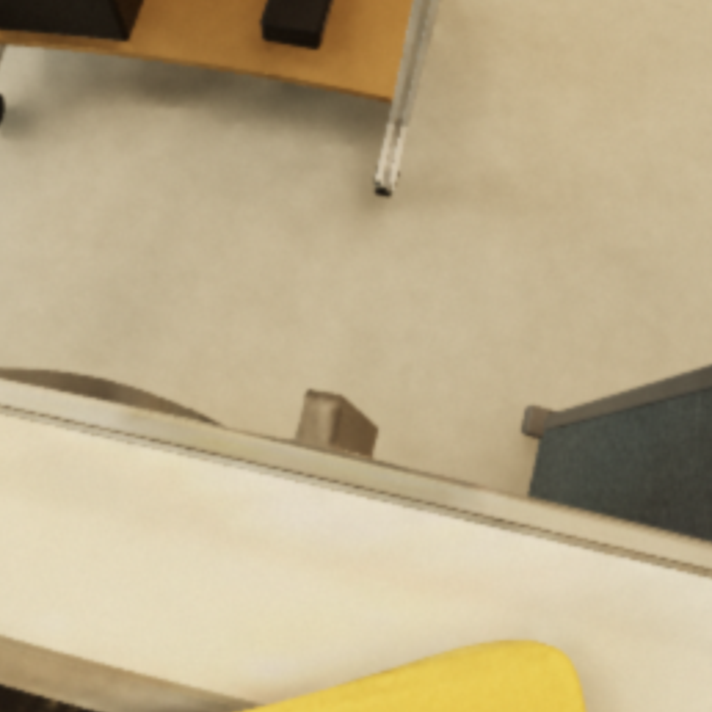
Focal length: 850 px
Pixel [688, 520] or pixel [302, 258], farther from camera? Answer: pixel [302, 258]
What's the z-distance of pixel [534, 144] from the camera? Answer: 90.4cm
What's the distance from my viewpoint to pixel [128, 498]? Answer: 14.5cm
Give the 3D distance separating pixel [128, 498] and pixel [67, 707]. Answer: 3.9cm
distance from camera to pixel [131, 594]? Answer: 14.2cm
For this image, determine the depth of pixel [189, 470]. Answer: 14.7cm
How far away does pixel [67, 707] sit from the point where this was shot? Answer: 13.3cm
